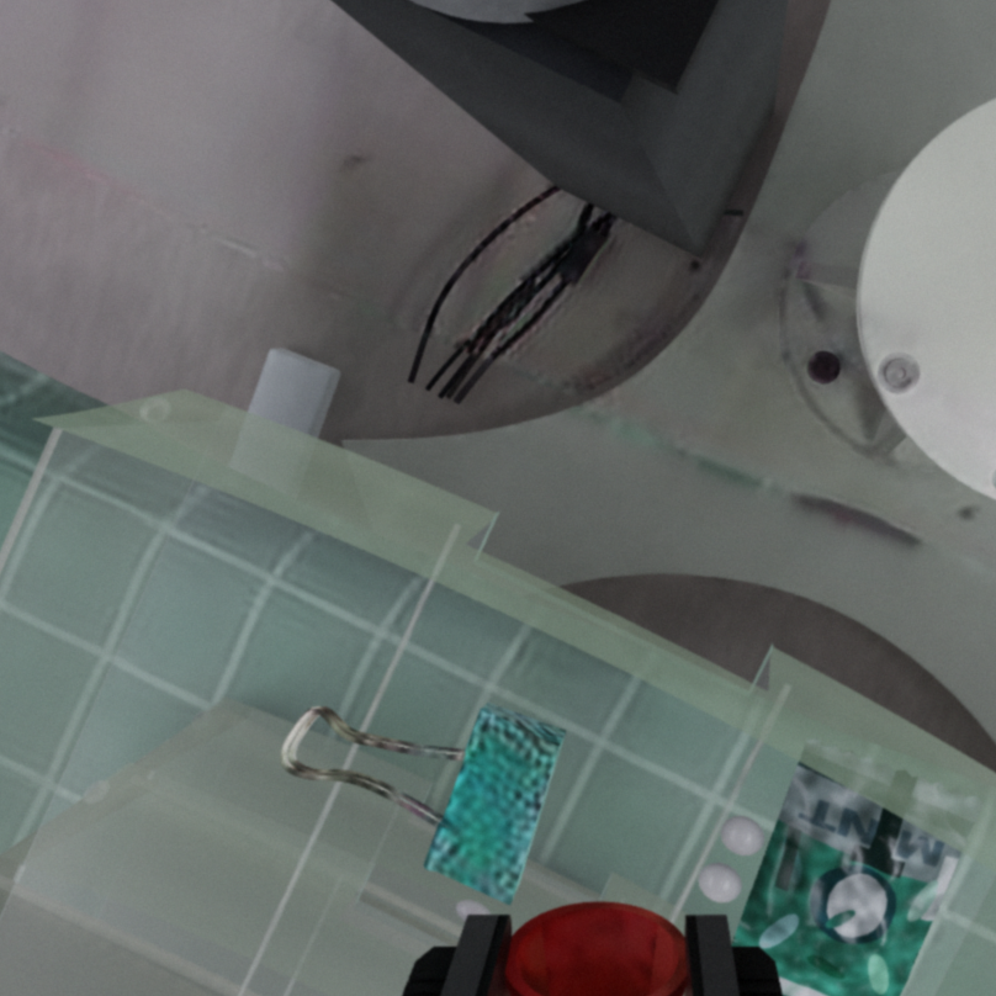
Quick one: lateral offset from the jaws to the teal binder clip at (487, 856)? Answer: 2.4 centimeters to the left.
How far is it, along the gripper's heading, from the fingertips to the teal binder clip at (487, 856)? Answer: Roughly 5.6 centimeters.
